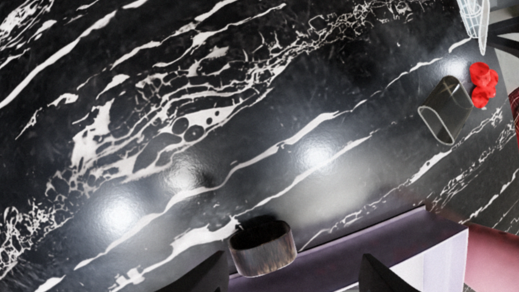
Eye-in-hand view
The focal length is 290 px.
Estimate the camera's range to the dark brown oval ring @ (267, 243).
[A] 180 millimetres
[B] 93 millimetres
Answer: [A]
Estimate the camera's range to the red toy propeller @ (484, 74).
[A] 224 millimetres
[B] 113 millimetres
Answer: [A]
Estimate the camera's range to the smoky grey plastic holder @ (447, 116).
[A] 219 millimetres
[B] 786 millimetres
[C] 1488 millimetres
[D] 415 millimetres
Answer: [A]
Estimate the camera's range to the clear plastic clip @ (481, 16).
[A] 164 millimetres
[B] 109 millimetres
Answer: [A]
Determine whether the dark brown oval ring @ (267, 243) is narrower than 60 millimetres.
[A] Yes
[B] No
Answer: [A]
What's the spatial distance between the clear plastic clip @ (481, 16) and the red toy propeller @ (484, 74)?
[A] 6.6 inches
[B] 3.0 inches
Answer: [B]
